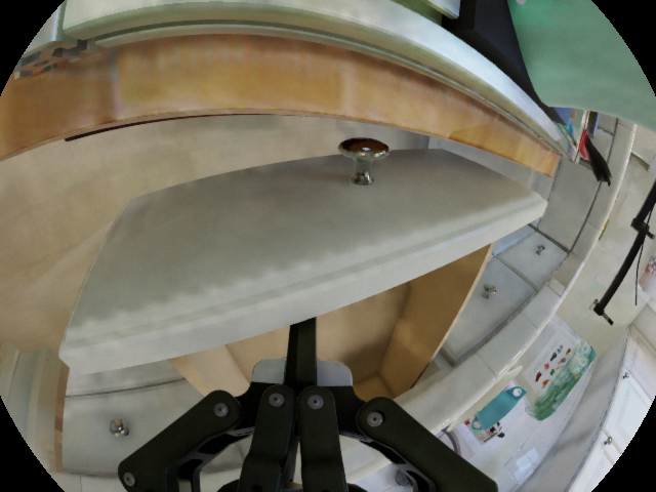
- In this image, which is closer: the counter drawer seen at (535, 265) or the blue cup seen at (493, 409)?
[A] the blue cup
[B] the counter drawer
- A
- What's the range from the camera to the spot at pixel (193, 124)?
[A] 31.5 centimeters
[B] 68.7 centimeters
- B
- Which is closer to the camera if you compare the spot at pixel (289, 378) and the spot at pixel (279, 199)?
[A] the spot at pixel (279, 199)
[B] the spot at pixel (289, 378)
- B
- what depth is the spot at pixel (401, 281) at
[A] 16.3 centimeters
[B] 10.5 centimeters
[C] 6.7 centimeters
- B
- Find the depth of the spot at pixel (195, 316).
[A] 2.0 centimeters
[B] 7.1 centimeters
[C] 3.1 centimeters
[D] 4.7 centimeters
- B
- Compute the norm of the vector from the blue cup seen at (493, 409) to the counter drawer seen at (535, 265).
[A] 21.0 centimeters
[B] 6.0 centimeters
[C] 11.2 centimeters
[D] 39.1 centimeters
- D
- what is distance of the spot at pixel (180, 405) to the camera
[A] 89.3 centimeters
[B] 25.9 centimeters
[C] 165.7 centimeters
[D] 48.1 centimeters
- B
